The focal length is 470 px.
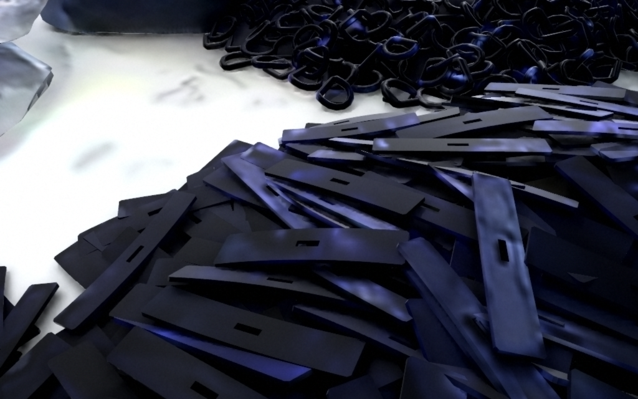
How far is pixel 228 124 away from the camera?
0.384 meters

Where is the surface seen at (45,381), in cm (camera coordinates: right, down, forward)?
(-11.8, 7.9, 20.2)

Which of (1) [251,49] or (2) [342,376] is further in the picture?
(1) [251,49]

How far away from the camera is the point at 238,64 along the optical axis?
453mm

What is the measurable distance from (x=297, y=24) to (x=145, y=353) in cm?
38.0

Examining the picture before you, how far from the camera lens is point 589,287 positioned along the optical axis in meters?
0.187

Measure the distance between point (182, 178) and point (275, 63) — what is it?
0.169 meters

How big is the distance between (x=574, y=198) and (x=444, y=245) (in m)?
0.075

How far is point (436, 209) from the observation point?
230 millimetres

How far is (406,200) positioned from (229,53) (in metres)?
0.309

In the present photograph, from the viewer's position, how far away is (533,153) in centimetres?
25.0

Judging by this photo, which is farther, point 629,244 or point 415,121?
point 415,121

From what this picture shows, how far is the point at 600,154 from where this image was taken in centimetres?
24.2

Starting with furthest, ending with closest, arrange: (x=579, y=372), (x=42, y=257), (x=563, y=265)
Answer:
1. (x=42, y=257)
2. (x=563, y=265)
3. (x=579, y=372)

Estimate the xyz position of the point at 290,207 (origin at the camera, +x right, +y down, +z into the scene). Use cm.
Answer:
(-1.6, 0.5, 26.2)

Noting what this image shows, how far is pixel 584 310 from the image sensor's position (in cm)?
18.8

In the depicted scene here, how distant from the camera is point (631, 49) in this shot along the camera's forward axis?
17.74 inches
